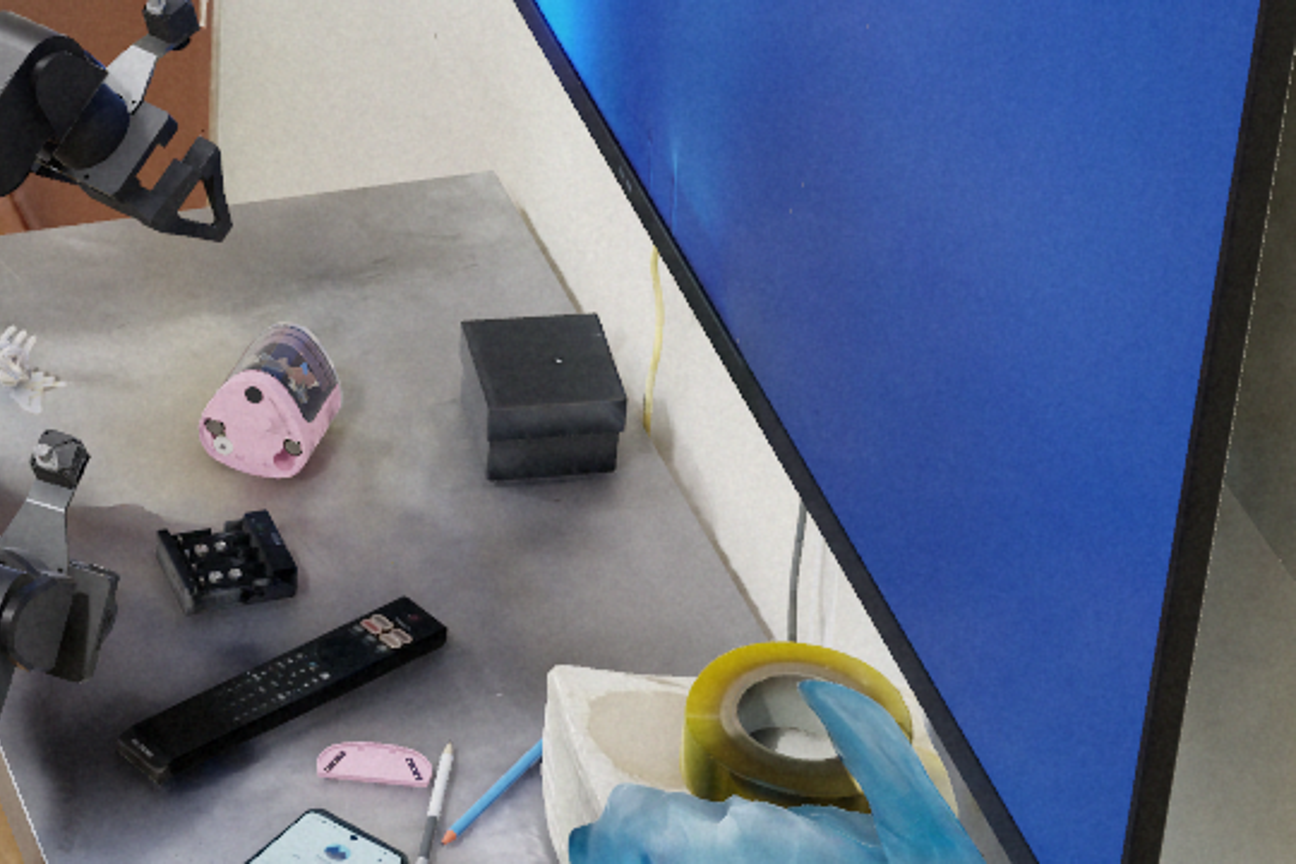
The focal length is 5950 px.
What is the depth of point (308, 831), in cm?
365.2
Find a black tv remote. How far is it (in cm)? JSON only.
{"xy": [363, 639], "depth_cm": 381.1}
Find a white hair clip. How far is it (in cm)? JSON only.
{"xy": [8, 366], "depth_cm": 403.9}
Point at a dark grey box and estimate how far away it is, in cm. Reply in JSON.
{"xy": [589, 450], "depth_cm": 398.6}
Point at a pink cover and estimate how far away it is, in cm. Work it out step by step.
Position in the image: (342, 762)
Edges: (319, 757), (431, 768)
Size in the image = √((431 - 319)² + (768 - 757)²) = 113 px
Real size ≈ 7.1 cm
Depth = focal length · real size / size in the image = 5950 · 7.1 / 113 = 373.8 cm
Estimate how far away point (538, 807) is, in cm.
371.3
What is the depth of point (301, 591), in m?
3.875
